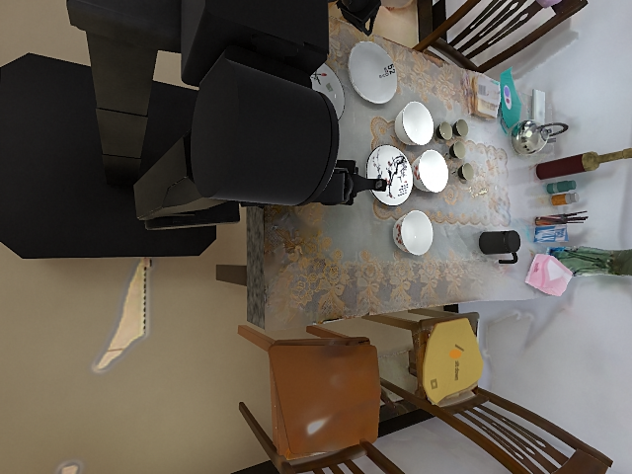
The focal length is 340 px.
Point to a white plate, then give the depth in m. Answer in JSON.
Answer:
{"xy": [383, 158], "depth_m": 1.004}

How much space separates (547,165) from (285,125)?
1.533 m

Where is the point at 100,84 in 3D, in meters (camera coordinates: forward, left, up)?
(0.468, 0.301, 0.213)

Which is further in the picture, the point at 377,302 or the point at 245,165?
the point at 377,302

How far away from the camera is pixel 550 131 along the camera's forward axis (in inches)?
50.42

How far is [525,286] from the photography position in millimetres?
1363

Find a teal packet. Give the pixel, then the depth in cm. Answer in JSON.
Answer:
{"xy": [510, 102], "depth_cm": 134.0}

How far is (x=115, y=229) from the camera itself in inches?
42.07

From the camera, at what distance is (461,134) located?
1.185 meters

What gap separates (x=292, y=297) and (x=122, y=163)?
21.22 inches

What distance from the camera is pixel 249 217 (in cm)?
90.5

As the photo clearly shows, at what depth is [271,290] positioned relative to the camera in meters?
0.808

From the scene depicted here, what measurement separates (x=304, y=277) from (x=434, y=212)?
0.532m

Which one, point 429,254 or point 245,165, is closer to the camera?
point 245,165

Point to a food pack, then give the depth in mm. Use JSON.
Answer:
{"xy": [482, 104], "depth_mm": 1214}

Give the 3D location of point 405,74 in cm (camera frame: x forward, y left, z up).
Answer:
(108.5, -28.9, 52.5)

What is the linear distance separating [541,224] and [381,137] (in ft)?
2.901

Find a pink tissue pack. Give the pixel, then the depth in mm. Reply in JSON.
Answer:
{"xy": [555, 273], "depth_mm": 1368}

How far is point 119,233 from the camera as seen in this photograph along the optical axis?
107.5cm

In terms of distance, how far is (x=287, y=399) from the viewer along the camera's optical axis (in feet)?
3.662

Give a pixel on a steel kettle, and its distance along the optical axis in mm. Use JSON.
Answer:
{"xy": [526, 132], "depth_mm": 1300}

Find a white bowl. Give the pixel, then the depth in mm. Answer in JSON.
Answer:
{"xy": [425, 175], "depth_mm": 1090}

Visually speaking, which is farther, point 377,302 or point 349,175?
point 377,302
